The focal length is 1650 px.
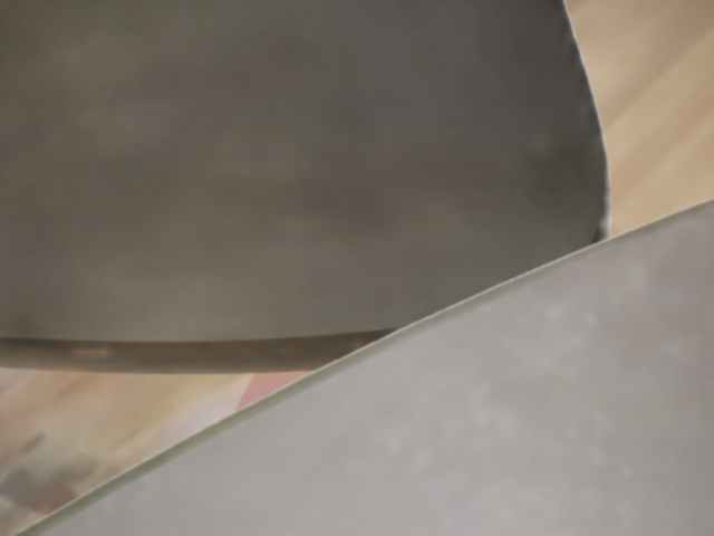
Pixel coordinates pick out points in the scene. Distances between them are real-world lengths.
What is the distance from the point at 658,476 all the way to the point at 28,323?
0.364 m

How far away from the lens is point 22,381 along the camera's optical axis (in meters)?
1.054

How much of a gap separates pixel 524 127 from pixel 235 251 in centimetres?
10.5

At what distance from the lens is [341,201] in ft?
1.795

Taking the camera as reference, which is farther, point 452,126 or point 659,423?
point 452,126

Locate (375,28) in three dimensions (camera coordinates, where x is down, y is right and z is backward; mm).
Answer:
(-84, 6, -578)

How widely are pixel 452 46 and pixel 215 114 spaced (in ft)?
0.279

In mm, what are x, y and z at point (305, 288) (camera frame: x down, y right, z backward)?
(7, -17, -534)

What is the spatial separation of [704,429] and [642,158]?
0.908 m

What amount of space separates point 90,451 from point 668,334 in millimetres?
844

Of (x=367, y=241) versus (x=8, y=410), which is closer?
(x=367, y=241)

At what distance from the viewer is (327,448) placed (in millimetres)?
211

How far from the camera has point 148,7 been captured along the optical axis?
59.1 centimetres

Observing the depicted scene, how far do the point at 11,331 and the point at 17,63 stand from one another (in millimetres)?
104

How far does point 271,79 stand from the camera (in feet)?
1.876

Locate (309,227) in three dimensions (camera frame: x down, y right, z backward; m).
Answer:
(-0.013, -0.016, -0.544)

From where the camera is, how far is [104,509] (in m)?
0.209

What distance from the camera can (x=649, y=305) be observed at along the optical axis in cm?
21.8

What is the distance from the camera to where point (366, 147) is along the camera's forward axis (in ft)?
1.822

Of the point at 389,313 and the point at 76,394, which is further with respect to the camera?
the point at 76,394

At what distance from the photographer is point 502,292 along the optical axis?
0.220 m

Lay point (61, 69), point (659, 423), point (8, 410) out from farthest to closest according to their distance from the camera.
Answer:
point (8, 410) → point (61, 69) → point (659, 423)

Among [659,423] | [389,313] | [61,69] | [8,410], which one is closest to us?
[659,423]
